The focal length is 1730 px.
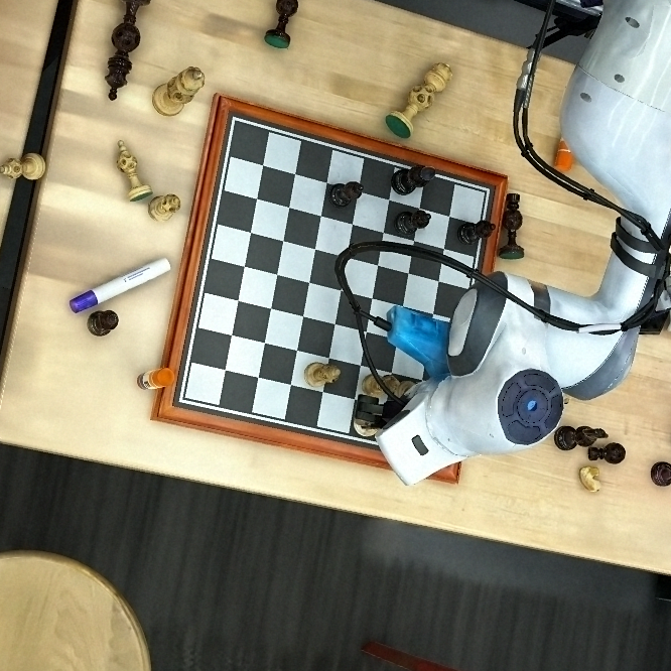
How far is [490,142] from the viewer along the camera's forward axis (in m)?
2.095

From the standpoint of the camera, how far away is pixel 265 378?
76.40 inches

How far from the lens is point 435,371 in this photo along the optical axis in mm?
1788

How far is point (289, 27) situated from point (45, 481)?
1.120 metres

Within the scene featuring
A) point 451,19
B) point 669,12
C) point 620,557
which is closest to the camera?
point 669,12

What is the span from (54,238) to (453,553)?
1.432 meters

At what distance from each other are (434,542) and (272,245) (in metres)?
1.271

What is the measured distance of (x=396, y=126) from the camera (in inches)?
79.92

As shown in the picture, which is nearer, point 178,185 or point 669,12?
point 669,12

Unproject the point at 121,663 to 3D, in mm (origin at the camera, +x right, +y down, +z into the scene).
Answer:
(-271, 415, 2190)

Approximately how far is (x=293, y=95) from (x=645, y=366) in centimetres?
55.6

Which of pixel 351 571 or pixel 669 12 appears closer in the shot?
pixel 669 12

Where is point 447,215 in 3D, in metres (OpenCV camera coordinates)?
(0.132, -0.142, 2.043)

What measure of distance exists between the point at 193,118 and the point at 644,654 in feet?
5.628

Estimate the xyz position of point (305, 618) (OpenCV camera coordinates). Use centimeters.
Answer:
(-5.2, 49.1, 300.6)

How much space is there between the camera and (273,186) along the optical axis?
6.441 feet

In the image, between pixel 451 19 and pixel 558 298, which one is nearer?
pixel 558 298

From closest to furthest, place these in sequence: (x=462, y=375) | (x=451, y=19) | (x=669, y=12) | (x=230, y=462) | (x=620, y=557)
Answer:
(x=669, y=12) < (x=462, y=375) < (x=230, y=462) < (x=620, y=557) < (x=451, y=19)

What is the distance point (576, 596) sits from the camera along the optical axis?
320.9cm

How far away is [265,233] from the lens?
1955 millimetres

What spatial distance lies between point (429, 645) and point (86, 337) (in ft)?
4.571

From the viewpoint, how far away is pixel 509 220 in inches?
81.53

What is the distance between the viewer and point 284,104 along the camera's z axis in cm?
199.9
